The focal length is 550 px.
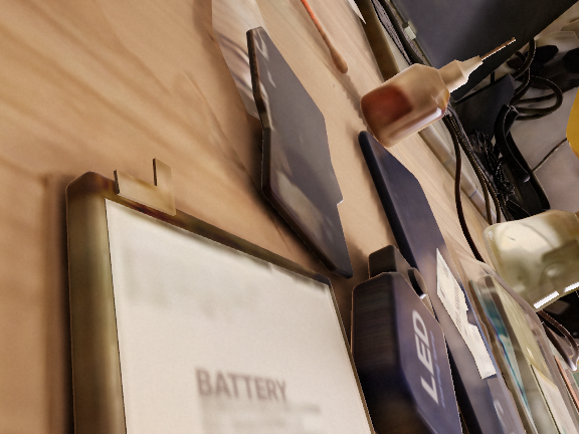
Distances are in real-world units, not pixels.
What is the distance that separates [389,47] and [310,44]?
146mm

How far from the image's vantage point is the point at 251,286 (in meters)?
0.085

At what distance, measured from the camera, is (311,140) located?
149 millimetres

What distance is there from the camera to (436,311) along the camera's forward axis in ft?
0.585

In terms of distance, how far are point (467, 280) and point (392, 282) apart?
0.169 metres

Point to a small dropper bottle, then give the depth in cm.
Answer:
(398,96), 23.0 cm

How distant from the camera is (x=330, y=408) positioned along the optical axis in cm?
8.8

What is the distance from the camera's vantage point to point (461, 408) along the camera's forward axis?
0.535 ft

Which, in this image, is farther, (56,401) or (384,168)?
(384,168)

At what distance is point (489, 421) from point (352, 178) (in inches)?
3.50

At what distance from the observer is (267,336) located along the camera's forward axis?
0.270ft

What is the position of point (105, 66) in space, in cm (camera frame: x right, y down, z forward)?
(-2.9, -2.4, 8.9)

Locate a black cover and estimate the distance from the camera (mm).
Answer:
(312, 182), 134 mm

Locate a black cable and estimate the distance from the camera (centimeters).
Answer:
(461, 143), 45.0 centimeters

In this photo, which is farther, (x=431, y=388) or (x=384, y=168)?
(x=384, y=168)

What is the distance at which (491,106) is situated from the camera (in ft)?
2.077

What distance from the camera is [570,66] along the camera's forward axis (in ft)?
2.125

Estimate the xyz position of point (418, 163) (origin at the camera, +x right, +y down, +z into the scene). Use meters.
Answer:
(0.075, -0.031, 0.316)

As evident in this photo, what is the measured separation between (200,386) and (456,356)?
0.425ft

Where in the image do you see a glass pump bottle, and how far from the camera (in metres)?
(533, 268), 0.376 metres

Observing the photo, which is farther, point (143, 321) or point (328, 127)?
point (328, 127)
